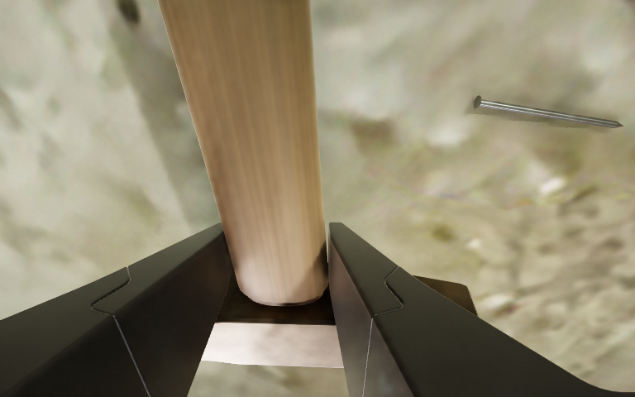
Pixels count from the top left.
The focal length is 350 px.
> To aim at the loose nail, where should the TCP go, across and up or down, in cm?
Right by 7.9 cm; up by 3.0 cm.
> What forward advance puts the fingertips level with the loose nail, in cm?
2.5 cm.
